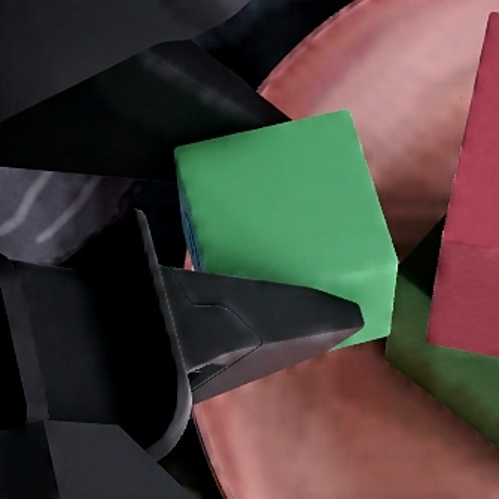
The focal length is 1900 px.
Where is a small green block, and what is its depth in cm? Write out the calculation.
Location: (286, 215)
Endpoints: (192, 262), (384, 219)
Apparent size = √((384 − 192)² + (262 − 219)²) = 197 px
True size ≈ 3.2 cm
Distance = focal length × true size ÷ apparent size = 1900 × 3.2 ÷ 197 = 30.9 cm
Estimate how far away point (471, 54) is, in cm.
46.8
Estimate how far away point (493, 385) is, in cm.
40.1
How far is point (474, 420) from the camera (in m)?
0.425
